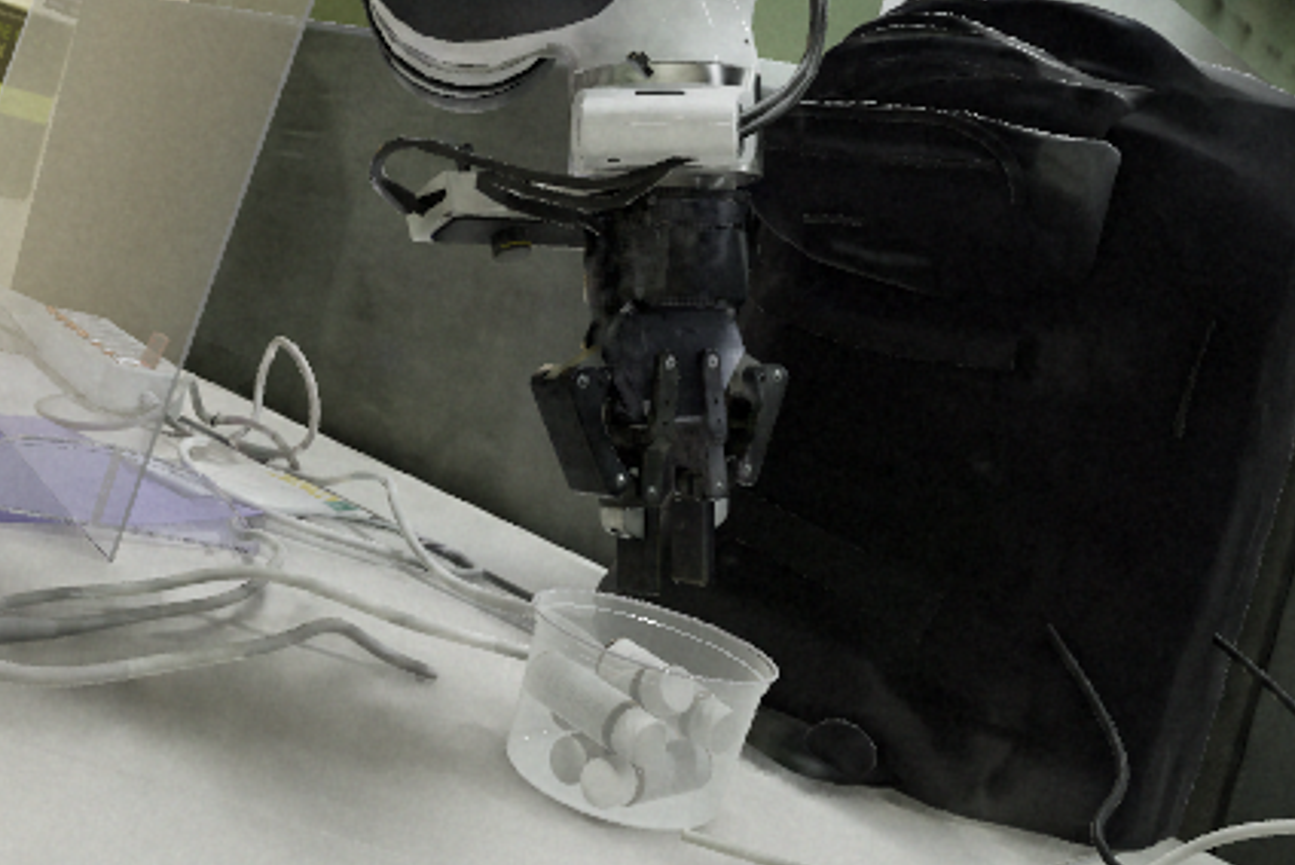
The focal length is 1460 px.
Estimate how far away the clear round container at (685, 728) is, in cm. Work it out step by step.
Real span ≈ 10.2 cm
Edges: (522, 676), (741, 749)
Apparent span = √((741 − 522)² + (749 − 676)²) = 231 px
Distance from the camera = focal length × real span / apparent span = 1460 × 10.2 / 231 = 64.5 cm
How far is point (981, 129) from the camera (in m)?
0.786
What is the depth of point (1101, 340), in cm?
78.0
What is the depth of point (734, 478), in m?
0.675
